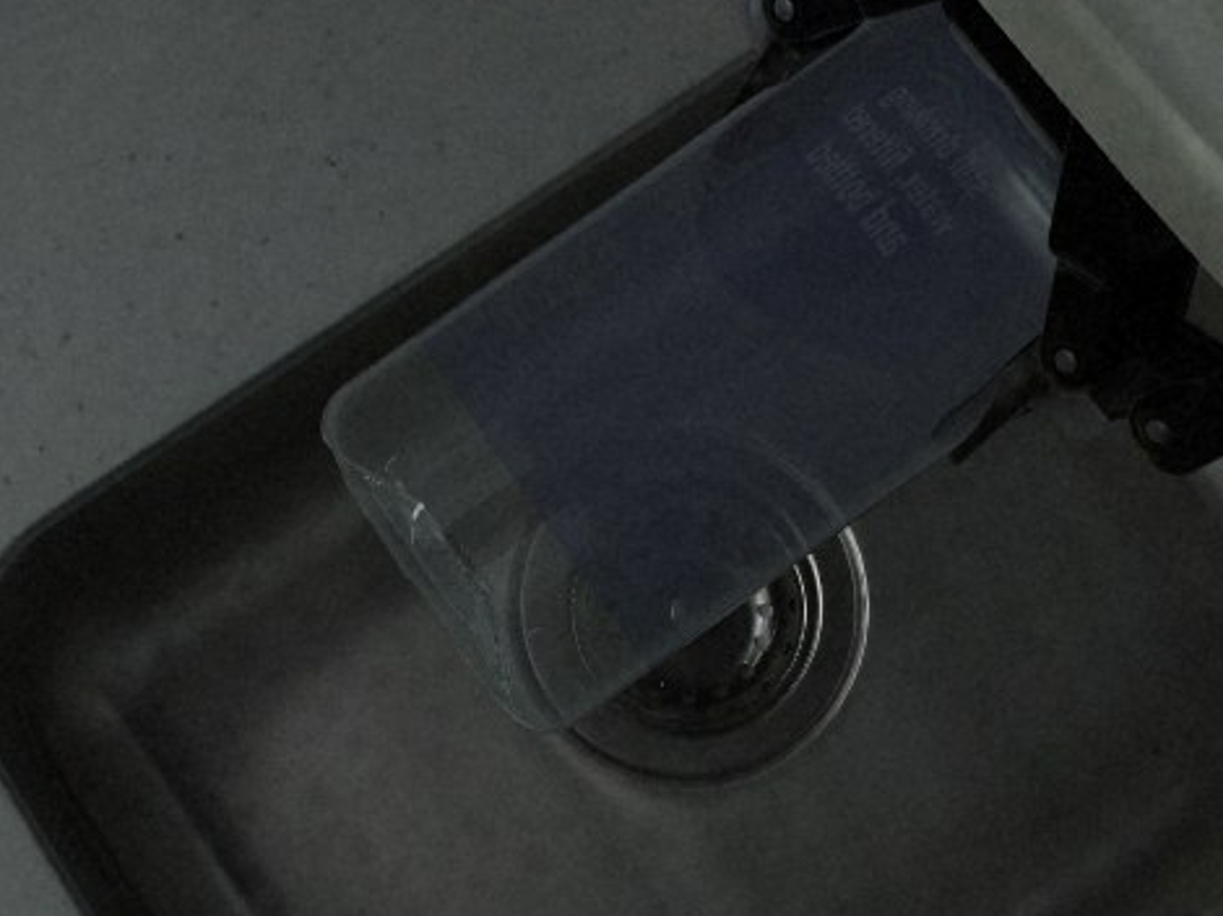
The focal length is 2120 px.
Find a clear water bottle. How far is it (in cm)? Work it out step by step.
Location: (513, 461)
Edges: (609, 197), (845, 528)
Span in the image = sqrt((845 - 609)^2 + (528 - 197)^2) = 407 px
Real span ≈ 7.0 cm
Distance from the camera = focal length * real span / span in the image = 2120 * 7.0 / 407 = 36.5 cm
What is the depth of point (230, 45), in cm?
60.5
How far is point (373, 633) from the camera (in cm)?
70.6
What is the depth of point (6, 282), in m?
0.584
